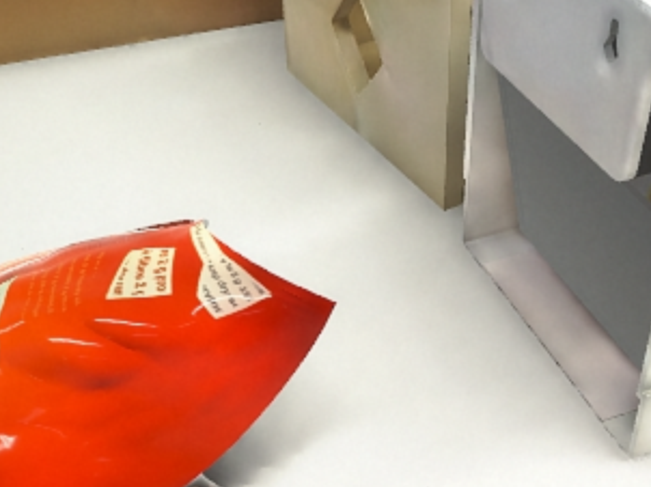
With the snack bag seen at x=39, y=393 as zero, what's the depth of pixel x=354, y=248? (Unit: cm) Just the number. 14.7
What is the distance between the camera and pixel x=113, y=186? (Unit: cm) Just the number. 42.5
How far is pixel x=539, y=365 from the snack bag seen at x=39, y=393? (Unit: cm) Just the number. 16.9
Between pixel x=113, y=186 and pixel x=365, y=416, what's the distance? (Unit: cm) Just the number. 17.2
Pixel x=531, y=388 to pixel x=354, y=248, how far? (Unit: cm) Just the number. 9.4
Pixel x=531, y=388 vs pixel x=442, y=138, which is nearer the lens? pixel x=531, y=388
